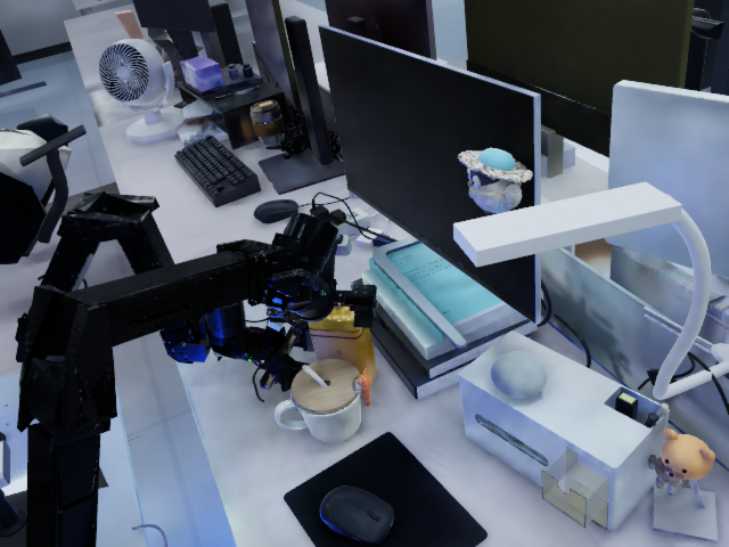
Quick sanity check: the plush toy at pixel (499, 173) more than 1 m out from the camera? (Y/N)
N.
At what distance from the camera does the black keyboard at pixel (223, 165) appear? Report lengths in m.
1.756 m, roughly.
How far away does the book at pixel (417, 337) sit from the point where this was shot? Report lengths in m.
1.016 m from the camera.
